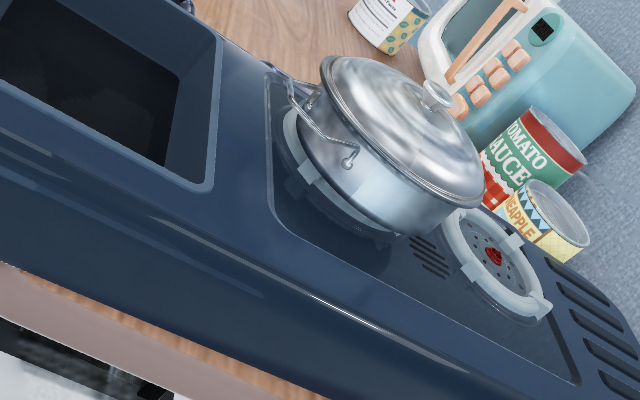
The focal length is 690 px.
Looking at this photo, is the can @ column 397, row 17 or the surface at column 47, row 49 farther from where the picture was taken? the can @ column 397, row 17
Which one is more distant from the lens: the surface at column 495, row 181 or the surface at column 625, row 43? the surface at column 625, row 43
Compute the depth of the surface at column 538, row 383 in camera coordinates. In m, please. 0.331 meters
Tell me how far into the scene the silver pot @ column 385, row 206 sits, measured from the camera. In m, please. 0.293 meters
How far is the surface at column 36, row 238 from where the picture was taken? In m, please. 0.220 meters
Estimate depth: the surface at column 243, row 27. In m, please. 0.497 meters
